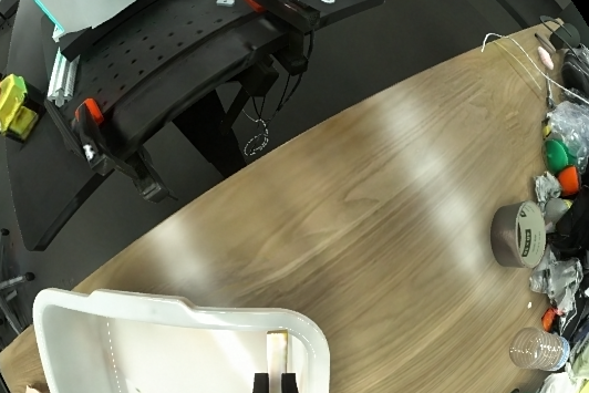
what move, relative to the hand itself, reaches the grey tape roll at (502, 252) Right: 28.0 cm / up: 4.9 cm / forward: 10.8 cm
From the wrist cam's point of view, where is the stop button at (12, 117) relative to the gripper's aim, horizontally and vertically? Left: 34.5 cm / up: 21.8 cm
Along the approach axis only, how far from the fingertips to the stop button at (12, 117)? Roughly 5.4 cm
